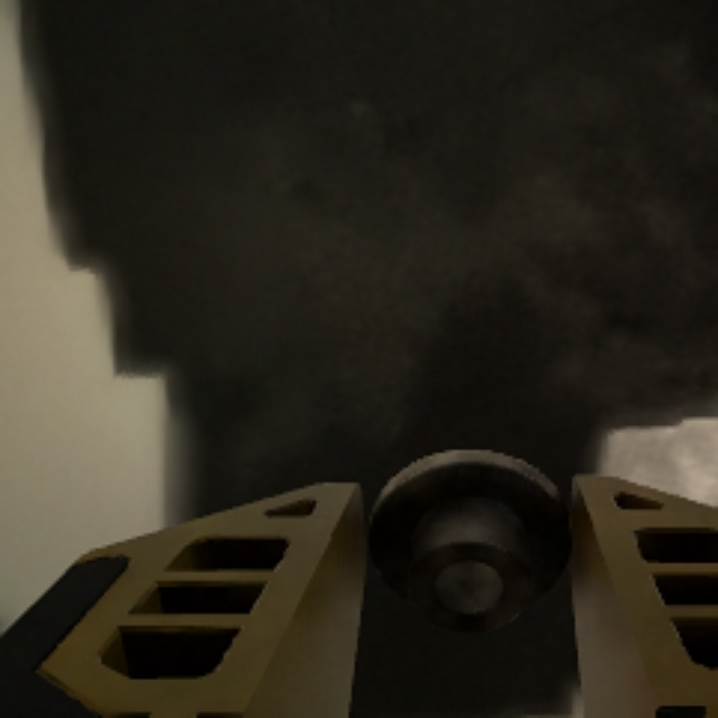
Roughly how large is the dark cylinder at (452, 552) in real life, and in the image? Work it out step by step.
Real span: about 2.2 cm
Edges: (405, 600), (536, 469)
Span in pixels = sqrt((536 - 405)^2 + (600 - 469)^2) = 185 px
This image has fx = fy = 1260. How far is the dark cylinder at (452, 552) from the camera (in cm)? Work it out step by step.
Depth = focal length * real span / span in pixels = 1260 * 2.2 / 185 = 15.0 cm
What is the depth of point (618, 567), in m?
0.126
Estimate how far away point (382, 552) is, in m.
0.160
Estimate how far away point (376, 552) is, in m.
0.160
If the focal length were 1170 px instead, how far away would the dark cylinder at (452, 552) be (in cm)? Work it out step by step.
Depth = focal length * real span / span in pixels = 1170 * 2.2 / 185 = 13.9 cm
